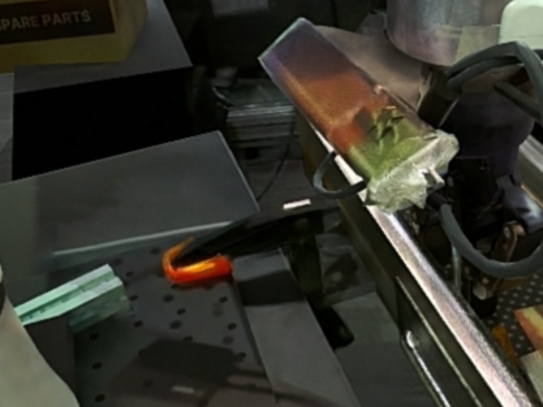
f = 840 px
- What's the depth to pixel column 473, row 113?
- Seen from the camera, pixel column 473, row 113 lies at a depth of 41.4 centimetres.
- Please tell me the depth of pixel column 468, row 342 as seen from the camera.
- The picture puts pixel column 468, row 342 at a depth of 42.5 centimetres.
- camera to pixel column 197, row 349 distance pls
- In this image, the depth of pixel column 197, row 349 is roughly 47.6 centimetres.
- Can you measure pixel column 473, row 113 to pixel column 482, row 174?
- The distance separating pixel column 473, row 113 and pixel column 482, row 174 is roughly 4.0 centimetres.
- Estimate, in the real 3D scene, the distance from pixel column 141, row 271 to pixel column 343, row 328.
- Measured point to point, pixel column 141, row 271 and pixel column 343, row 328 are 14.2 centimetres apart.
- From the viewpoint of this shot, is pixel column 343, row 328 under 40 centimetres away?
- nope
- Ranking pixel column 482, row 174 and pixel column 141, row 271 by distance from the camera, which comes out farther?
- From the camera's viewpoint, the farther of pixel column 482, row 174 and pixel column 141, row 271 is pixel column 141, row 271.
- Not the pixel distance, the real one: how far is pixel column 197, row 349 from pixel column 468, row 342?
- Pixel column 197, row 349 and pixel column 468, row 342 are 14.9 centimetres apart.
